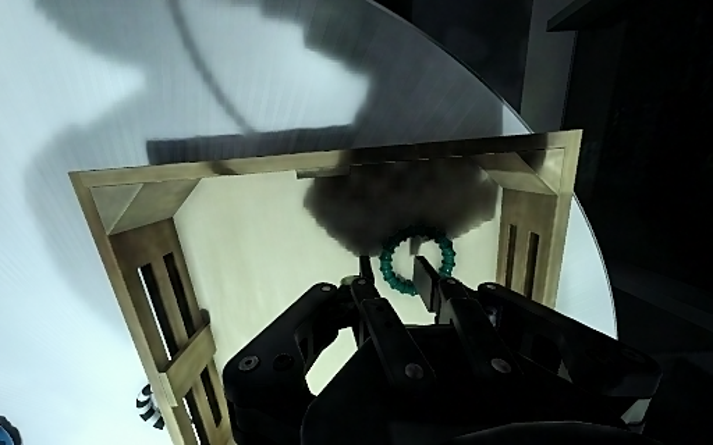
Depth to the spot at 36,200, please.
178 mm
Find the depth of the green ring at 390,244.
182 mm
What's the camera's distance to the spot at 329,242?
190 mm
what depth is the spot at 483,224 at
190 mm
